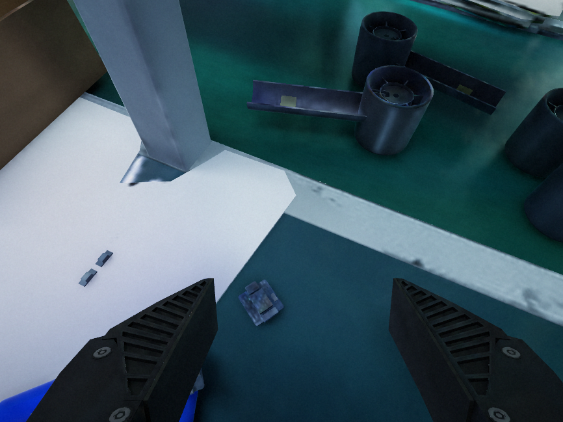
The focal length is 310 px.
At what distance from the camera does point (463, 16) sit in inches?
18.90

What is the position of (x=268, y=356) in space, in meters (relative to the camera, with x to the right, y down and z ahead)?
(-0.009, 0.099, 0.207)

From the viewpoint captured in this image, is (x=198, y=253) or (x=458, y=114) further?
(x=458, y=114)

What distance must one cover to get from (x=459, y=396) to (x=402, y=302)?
0.047 metres

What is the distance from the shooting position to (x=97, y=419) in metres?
0.074

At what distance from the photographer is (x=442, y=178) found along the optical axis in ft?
0.989

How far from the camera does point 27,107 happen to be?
11.74 inches

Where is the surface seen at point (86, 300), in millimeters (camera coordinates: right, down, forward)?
(-138, 64, 225)

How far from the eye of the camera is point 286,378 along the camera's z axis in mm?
200

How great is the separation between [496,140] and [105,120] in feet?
1.362

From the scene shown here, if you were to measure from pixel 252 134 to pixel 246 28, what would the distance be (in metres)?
0.208

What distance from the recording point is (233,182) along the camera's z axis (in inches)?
11.22

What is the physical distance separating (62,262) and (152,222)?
69 millimetres

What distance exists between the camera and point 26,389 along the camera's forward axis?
7.70 inches

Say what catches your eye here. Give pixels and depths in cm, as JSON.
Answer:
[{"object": "small square electronic module", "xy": [257, 294], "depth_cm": 22.5}]

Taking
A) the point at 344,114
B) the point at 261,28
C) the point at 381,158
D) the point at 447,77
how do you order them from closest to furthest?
the point at 344,114 → the point at 381,158 → the point at 447,77 → the point at 261,28

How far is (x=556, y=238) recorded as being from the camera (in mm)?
258

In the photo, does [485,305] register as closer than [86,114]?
Yes
